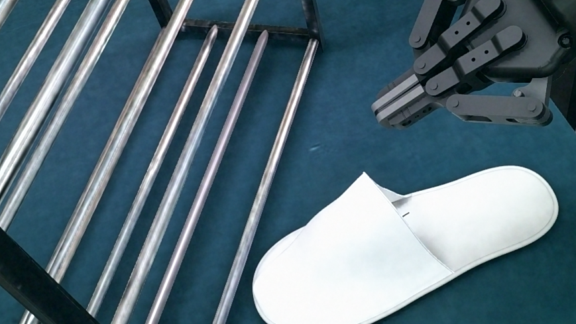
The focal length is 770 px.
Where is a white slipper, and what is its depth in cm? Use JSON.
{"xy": [371, 261], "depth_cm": 63.1}
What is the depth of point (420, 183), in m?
0.711
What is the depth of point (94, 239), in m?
0.740
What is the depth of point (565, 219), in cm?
66.4
